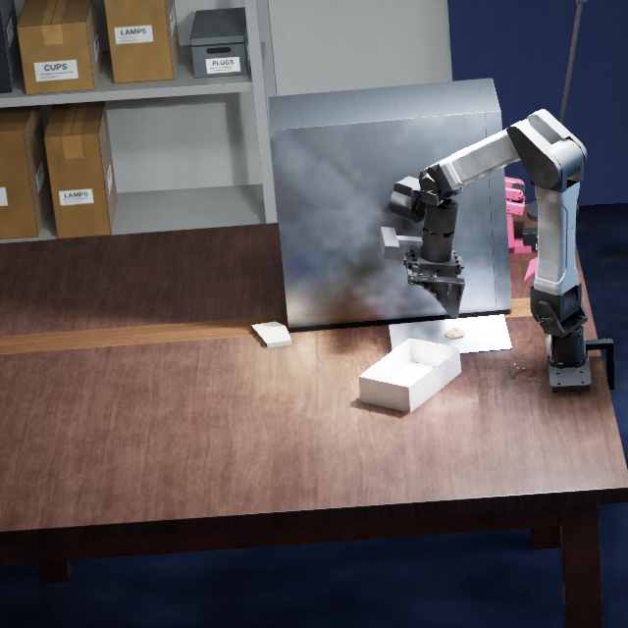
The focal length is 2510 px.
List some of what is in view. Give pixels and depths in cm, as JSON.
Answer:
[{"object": "small flat box", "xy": [269, 339], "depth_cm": 454.8}, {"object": "white box", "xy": [388, 378], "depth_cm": 437.0}]

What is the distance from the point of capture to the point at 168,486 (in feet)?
13.428

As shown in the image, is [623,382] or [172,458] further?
[623,382]

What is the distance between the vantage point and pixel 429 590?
5.153m

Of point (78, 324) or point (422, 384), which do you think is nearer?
point (422, 384)

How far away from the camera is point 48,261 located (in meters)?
4.989

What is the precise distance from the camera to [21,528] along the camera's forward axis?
4.005 meters

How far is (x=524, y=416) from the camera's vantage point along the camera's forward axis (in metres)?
4.212

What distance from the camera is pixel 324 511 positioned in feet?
13.068

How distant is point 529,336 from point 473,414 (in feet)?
1.028

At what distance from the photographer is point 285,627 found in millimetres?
5068

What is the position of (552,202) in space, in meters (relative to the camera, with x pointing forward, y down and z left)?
(4.209, -0.187, -0.401)

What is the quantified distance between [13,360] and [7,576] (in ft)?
2.977

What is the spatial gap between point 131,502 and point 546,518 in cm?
67.0

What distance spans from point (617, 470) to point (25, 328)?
1.259 metres

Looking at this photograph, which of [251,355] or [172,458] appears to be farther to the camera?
[251,355]

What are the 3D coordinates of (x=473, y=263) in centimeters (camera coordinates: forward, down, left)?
(454.2, -9.2, -28.9)

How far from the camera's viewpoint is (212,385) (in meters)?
4.420
